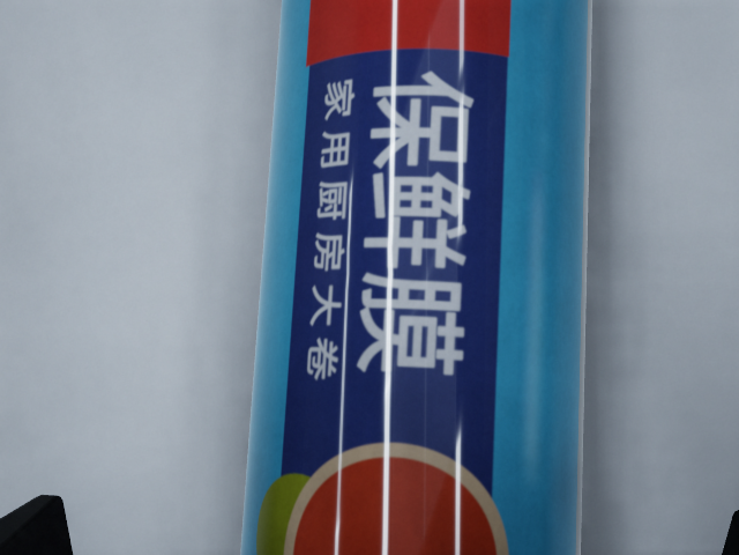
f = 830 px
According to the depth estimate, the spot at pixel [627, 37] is 187 millimeters from the camera.
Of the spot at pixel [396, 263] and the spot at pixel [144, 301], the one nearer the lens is the spot at pixel [396, 263].
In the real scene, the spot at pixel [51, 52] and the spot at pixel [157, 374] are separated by 77 millimeters, point to point.
